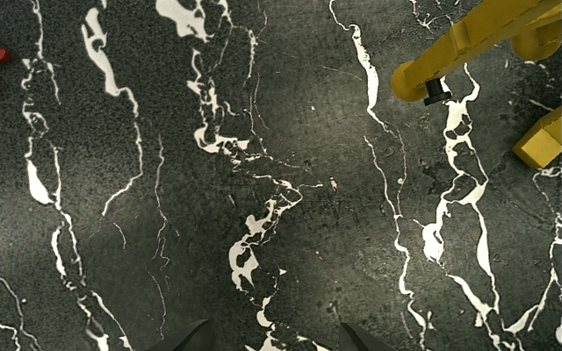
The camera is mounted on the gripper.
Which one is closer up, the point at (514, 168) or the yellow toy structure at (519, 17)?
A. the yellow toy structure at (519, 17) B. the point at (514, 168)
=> A. the yellow toy structure at (519, 17)
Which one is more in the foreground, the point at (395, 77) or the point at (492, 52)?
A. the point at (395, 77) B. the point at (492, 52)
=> A. the point at (395, 77)
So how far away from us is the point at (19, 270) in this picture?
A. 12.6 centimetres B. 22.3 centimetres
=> B. 22.3 centimetres
